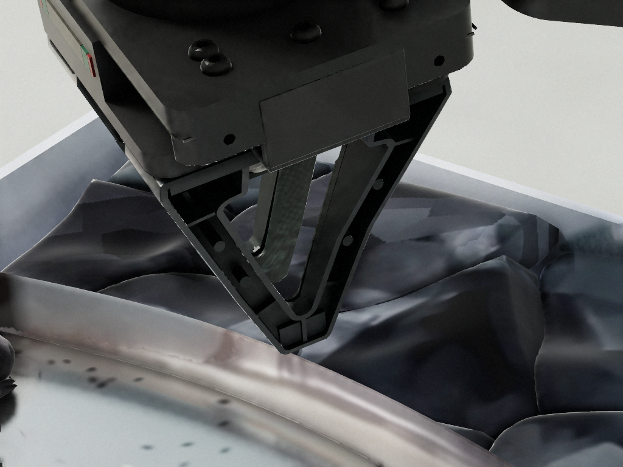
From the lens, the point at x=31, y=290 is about 52.5 cm away.
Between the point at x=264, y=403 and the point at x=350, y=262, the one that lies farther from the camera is the point at x=264, y=403.
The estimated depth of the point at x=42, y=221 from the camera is 82.7 cm.
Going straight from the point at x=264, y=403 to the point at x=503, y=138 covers 46.7 cm.
